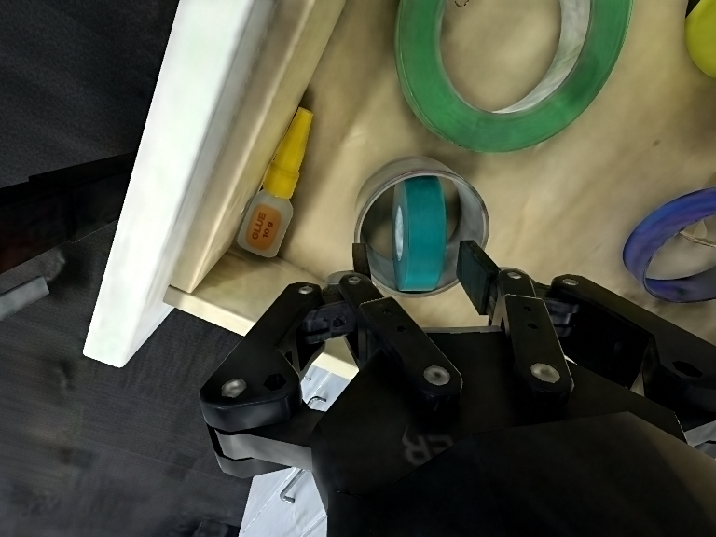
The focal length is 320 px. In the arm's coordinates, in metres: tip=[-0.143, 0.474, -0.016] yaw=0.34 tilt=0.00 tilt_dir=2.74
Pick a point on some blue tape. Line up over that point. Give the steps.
Blue tape: at (638, 248)
Going straight down, the gripper lands at: (407, 242)
Offset right in the image ~ 0.175 m
Offset up in the image ~ -0.023 m
Image right, in the arm's axes = (cos(yaw), sin(yaw)) = (cos(0.34), sin(0.34)) = (0.943, 0.333)
Image up, in the arm's axes = (-sin(yaw), cos(yaw)) = (-0.333, 0.943)
Move = offset right * image right + offset up * image up = 0.175 * (0.943, 0.333) + (-0.023) * (-0.333, 0.943) = (0.173, 0.037) m
Target = tip + move = (-0.143, 0.474) + (0.173, 0.037) = (0.030, 0.511) m
Length of the move = sqrt(0.173**2 + 0.037**2) = 0.177 m
Already lined up (within 0.02 m)? 0.177 >= 0.02, so no
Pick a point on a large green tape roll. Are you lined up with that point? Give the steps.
Large green tape roll: at (585, 71)
Going straight down, the gripper lands at: (407, 242)
Offset right in the image ~ 0.096 m
Offset up in the image ~ 0.087 m
Image right, in the arm's axes = (cos(yaw), sin(yaw)) = (cos(0.34), sin(0.34)) = (0.943, 0.333)
Image up, in the arm's axes = (-sin(yaw), cos(yaw)) = (-0.333, 0.943)
Move = offset right * image right + offset up * image up = 0.096 * (0.943, 0.333) + 0.087 * (-0.333, 0.943) = (0.062, 0.114) m
Target = tip + move = (-0.143, 0.474) + (0.062, 0.114) = (-0.081, 0.588) m
Length of the move = sqrt(0.062**2 + 0.114**2) = 0.130 m
Lined up (within 0.02 m)? 0.130 >= 0.02, so no
